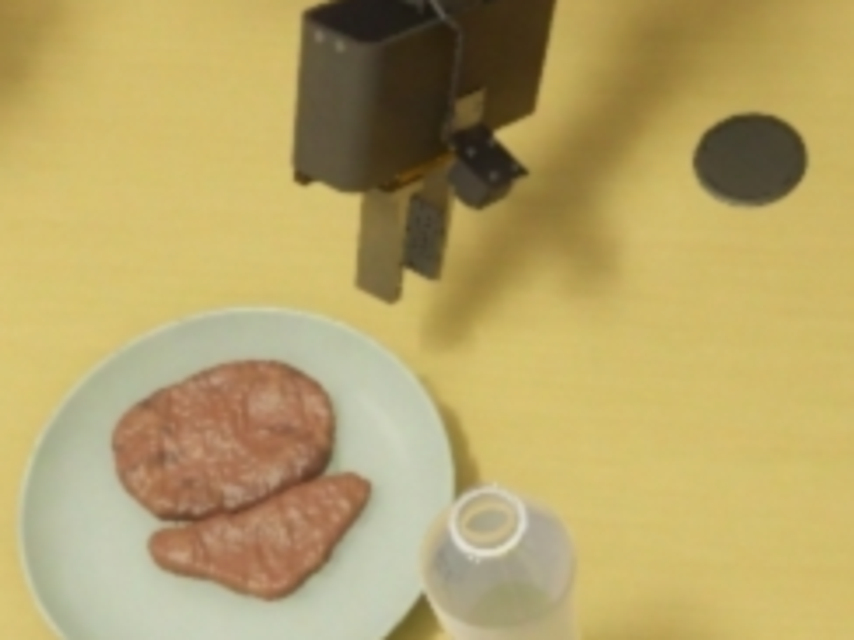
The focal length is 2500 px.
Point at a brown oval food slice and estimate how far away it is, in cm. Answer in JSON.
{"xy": [173, 431], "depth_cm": 125.4}
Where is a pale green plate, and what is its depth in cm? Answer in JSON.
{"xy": [113, 596], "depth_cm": 123.7}
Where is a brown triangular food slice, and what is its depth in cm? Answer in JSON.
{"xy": [288, 526], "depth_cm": 122.2}
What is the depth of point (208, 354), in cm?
127.6
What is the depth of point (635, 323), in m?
1.26
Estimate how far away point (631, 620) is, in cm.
118.6
